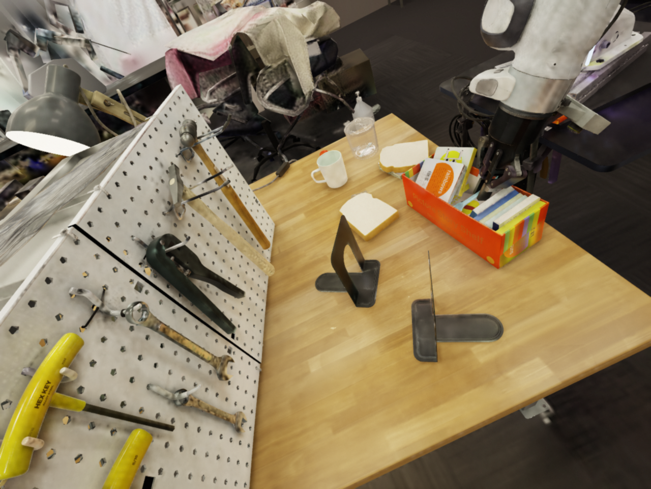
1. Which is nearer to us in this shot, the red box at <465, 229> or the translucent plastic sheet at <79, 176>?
the translucent plastic sheet
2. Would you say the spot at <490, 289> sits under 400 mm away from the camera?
nope
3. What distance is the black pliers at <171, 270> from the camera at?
about 410 mm
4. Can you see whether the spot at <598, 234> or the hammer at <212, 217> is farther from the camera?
the spot at <598, 234>
